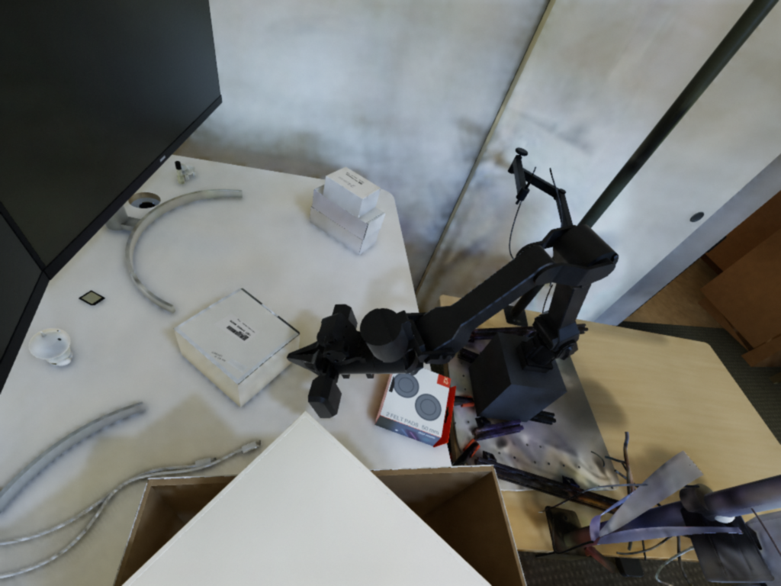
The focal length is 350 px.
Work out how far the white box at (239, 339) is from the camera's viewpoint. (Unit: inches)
22.8 inches
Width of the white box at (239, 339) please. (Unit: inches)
6.6 inches
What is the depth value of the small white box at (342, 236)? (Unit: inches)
35.6 inches
